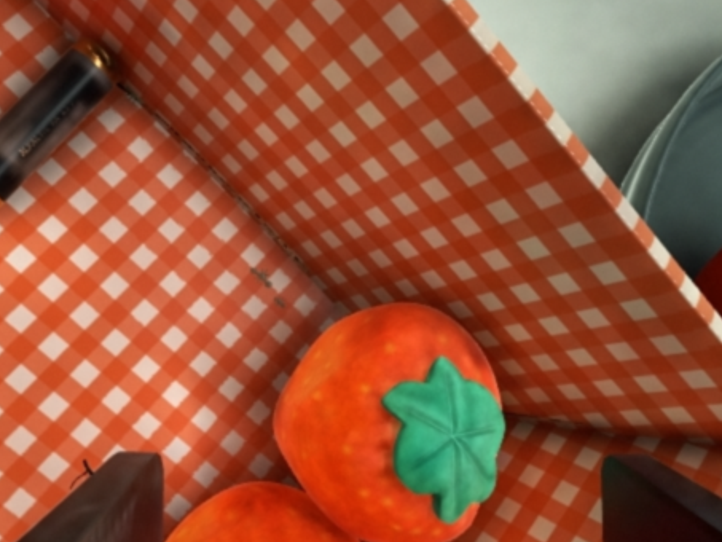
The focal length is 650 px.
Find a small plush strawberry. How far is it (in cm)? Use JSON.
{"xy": [365, 389], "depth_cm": 14.2}
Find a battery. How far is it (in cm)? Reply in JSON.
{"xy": [90, 62], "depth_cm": 16.3}
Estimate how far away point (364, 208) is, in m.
0.156
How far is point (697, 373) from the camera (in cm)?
13.4
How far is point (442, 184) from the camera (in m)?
0.136
